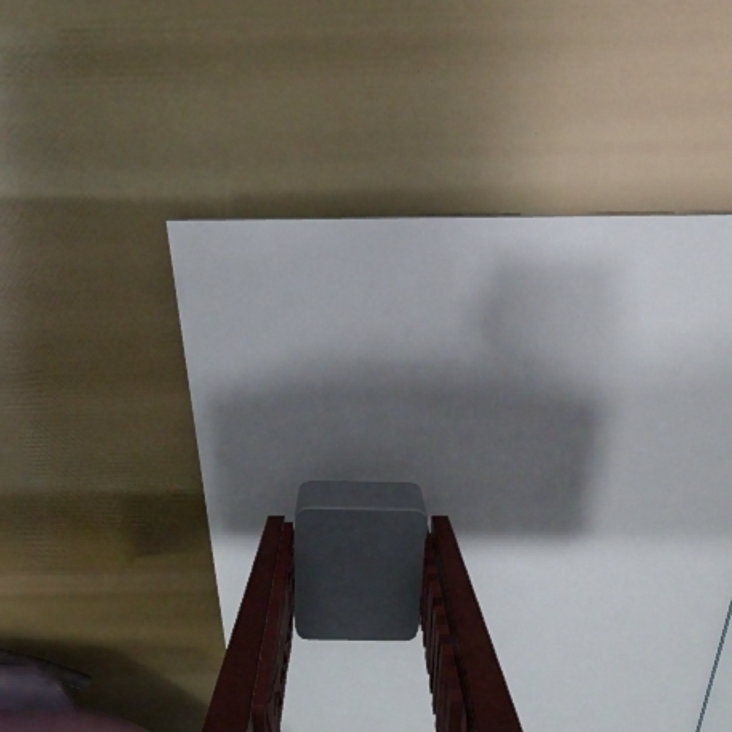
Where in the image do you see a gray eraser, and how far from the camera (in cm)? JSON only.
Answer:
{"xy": [353, 561], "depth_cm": 11.8}

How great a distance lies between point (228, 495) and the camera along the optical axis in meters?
0.147

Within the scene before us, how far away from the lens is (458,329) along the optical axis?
12.9cm

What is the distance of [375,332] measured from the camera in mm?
128

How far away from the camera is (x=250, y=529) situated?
5.99 inches

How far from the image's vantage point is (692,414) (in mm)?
140

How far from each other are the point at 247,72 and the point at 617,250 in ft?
0.297

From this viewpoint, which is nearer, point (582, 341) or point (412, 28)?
point (412, 28)

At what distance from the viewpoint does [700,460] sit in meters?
0.145

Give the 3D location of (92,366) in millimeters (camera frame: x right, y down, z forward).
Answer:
(-70, 0, 135)

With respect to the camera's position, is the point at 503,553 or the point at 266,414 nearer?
the point at 266,414

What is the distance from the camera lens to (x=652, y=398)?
5.41 inches

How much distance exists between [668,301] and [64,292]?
5.67 inches

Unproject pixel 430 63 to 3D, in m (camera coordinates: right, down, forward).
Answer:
(0.013, -0.064, 0.108)

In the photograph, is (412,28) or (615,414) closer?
(412,28)

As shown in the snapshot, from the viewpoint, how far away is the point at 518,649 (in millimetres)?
173

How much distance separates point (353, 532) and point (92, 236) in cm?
8.9
